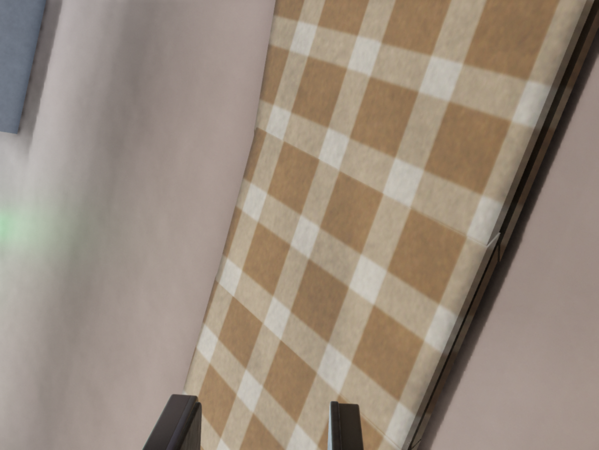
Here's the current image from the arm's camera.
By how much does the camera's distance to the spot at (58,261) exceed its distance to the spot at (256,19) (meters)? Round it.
0.17m.

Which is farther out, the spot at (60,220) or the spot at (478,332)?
The spot at (60,220).

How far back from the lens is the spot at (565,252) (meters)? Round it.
0.20m.

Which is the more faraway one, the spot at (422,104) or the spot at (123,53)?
The spot at (123,53).

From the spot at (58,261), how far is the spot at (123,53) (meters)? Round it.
0.17m.

